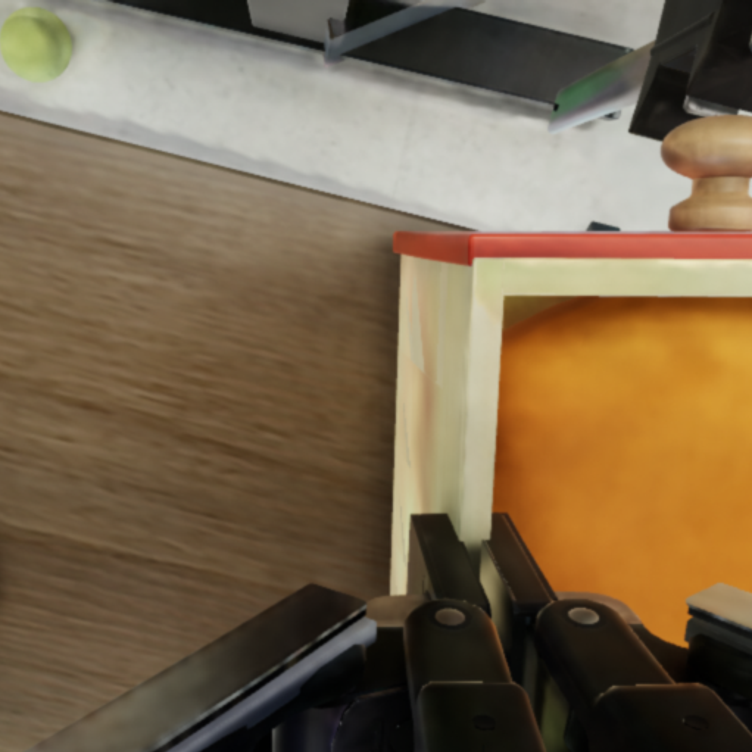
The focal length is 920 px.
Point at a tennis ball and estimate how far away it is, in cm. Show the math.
Position in the image: (40, 41)
Opposite edges: (0, 44), (72, 44)
Size in pixels = 72 - 0 = 72 px
Real size ~ 6.3 cm
Depth = focal length * real size / size in pixels = 920 * 6.3 / 72 = 80.5 cm
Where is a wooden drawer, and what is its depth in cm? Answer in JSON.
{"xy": [431, 411], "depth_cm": 18.4}
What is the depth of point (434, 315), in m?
0.18
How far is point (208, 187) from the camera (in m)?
0.24
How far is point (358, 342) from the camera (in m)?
0.24
